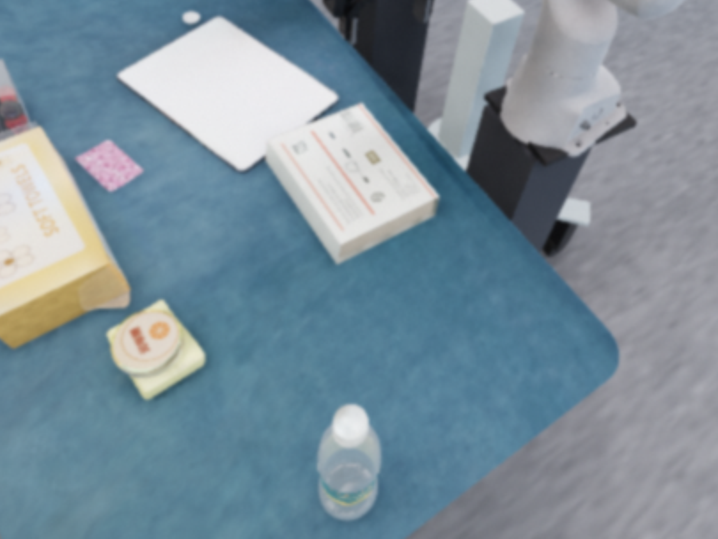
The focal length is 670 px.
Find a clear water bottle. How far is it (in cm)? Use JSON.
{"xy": [343, 467], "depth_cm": 60.2}
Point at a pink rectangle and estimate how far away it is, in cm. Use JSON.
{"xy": [109, 172], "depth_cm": 95.2}
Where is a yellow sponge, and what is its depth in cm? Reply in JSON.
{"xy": [188, 360], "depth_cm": 77.7}
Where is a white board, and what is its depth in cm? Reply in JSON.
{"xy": [211, 71], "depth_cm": 109.7}
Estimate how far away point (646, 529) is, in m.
1.430
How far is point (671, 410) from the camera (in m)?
1.603
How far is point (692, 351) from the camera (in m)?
1.709
